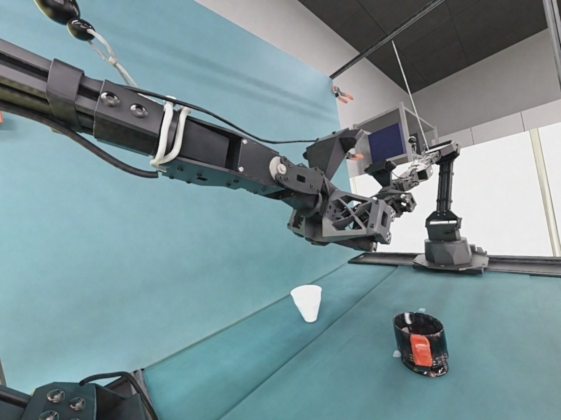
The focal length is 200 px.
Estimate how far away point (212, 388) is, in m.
0.363
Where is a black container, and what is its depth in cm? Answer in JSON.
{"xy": [425, 339], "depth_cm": 30.0}
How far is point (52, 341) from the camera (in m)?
0.374
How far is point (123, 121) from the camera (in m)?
0.128
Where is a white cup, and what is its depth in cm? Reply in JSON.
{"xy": [309, 308], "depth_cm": 51.0}
